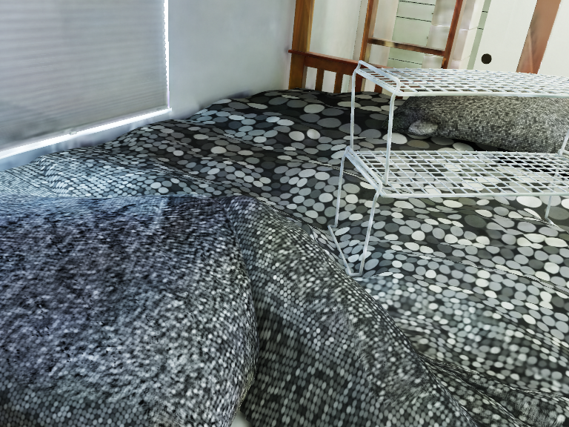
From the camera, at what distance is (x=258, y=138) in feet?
5.181

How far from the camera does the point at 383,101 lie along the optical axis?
207.5 centimetres

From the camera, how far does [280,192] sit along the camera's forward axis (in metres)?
1.260

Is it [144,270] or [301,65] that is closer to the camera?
[144,270]

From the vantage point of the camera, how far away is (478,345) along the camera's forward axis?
0.779 m

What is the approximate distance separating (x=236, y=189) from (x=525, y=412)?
79.2 centimetres

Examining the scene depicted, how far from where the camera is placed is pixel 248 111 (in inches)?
71.09

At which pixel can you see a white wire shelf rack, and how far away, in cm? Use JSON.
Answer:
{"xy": [362, 73], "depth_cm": 97.1}

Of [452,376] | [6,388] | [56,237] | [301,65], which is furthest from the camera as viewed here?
[301,65]

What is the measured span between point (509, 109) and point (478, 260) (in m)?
0.748

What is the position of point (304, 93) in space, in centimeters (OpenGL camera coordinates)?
(8.5, 51.9, -209.6)

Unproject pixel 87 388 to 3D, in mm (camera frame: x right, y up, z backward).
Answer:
(-216, -191, -528)

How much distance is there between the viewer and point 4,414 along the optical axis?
520 millimetres

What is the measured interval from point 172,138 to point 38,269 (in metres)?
0.886

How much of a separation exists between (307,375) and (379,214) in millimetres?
595

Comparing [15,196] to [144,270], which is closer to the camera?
[144,270]

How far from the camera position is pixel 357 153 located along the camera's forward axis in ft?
3.596

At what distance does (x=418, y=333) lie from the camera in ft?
2.576
